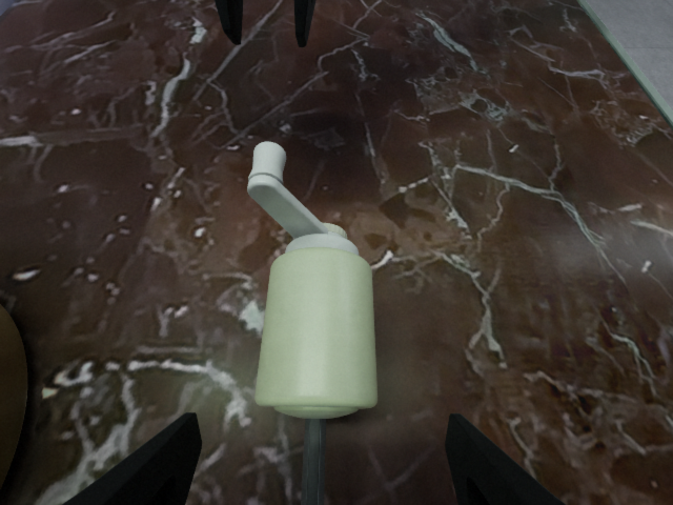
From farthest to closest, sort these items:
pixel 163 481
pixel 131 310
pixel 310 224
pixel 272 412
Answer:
pixel 131 310
pixel 272 412
pixel 310 224
pixel 163 481

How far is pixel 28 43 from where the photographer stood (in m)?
0.330

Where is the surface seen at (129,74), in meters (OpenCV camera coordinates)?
(-0.209, -0.180, 0.308)

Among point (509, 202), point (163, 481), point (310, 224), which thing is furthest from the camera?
point (509, 202)

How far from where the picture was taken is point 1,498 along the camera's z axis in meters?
0.151

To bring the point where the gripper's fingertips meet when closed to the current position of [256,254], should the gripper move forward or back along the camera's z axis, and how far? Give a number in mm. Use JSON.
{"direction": "forward", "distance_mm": 123}

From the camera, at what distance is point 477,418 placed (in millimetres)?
170

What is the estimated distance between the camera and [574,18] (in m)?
0.371

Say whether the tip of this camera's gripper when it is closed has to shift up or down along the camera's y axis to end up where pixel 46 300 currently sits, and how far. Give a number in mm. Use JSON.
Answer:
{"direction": "up", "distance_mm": 22}

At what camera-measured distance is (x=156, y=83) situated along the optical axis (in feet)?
0.990

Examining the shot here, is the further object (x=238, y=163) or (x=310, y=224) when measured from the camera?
(x=238, y=163)

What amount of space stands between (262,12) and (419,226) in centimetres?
34.0

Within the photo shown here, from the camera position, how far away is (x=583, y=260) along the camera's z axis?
21.7 cm

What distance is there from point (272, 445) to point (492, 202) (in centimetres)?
22.5

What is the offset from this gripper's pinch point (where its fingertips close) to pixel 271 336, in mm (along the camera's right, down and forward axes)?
(-20, -22, 21)

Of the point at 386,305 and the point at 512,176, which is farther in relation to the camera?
the point at 512,176

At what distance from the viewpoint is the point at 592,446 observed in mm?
164

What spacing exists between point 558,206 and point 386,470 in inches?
8.86

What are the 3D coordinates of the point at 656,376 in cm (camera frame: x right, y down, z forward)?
(19.1, 7.4, 18.1)

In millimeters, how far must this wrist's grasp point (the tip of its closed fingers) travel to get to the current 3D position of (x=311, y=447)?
24

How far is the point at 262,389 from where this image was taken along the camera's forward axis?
0.350 ft

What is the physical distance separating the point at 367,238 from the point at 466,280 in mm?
74

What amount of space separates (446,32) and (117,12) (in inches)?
15.33

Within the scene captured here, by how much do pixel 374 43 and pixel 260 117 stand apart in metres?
0.167

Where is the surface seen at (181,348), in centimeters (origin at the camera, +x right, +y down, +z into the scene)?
(-9.4, 5.8, 18.5)

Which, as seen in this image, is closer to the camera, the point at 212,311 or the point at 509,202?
the point at 212,311

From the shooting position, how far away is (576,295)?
0.205 meters
